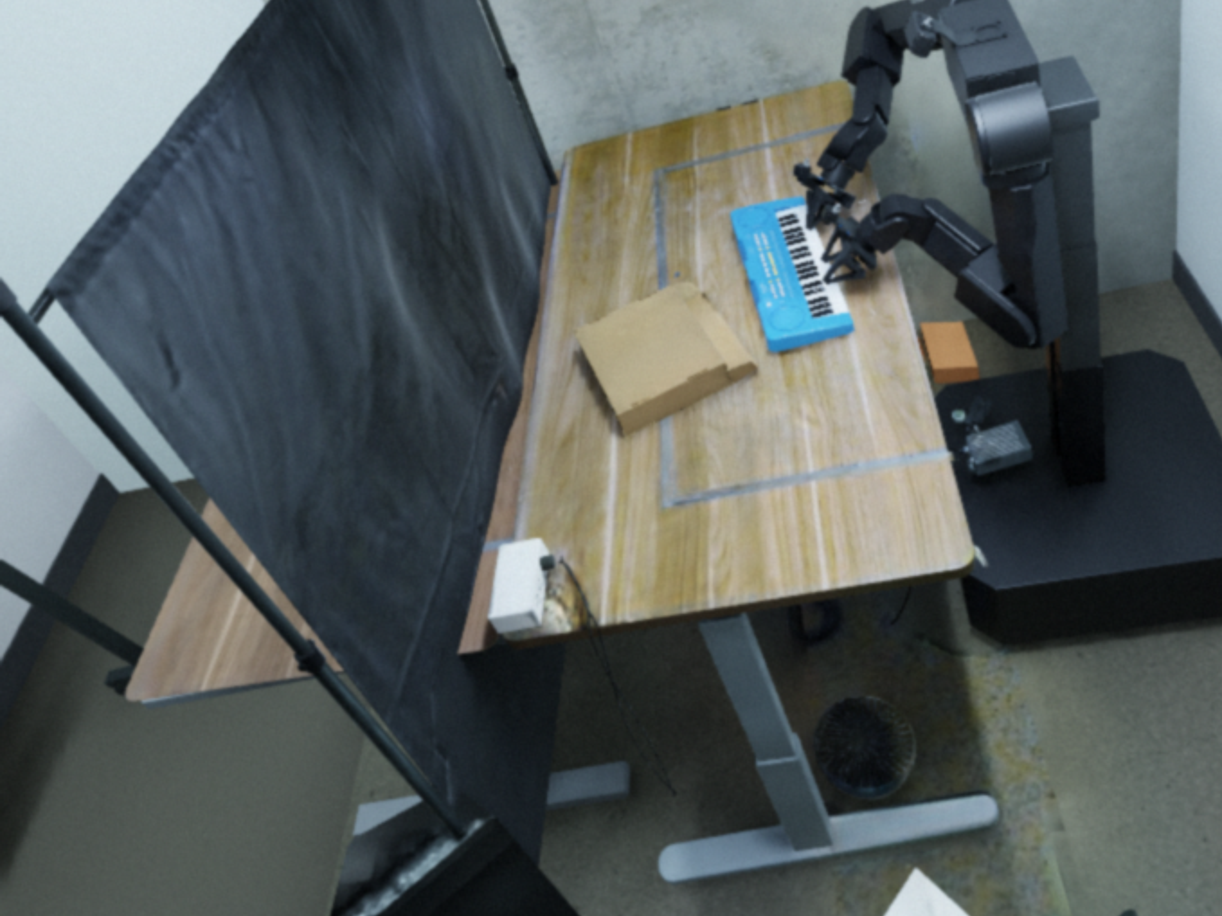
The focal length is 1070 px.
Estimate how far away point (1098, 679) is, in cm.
225.7
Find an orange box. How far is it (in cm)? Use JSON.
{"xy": [961, 368], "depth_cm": 295.4}
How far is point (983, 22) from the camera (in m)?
1.766
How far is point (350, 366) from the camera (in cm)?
157.0
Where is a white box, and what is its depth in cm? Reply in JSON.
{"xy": [513, 598], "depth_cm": 164.7}
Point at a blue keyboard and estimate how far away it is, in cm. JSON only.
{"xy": [790, 267], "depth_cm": 209.2}
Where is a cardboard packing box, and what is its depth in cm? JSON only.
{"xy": [652, 359], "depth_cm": 196.4}
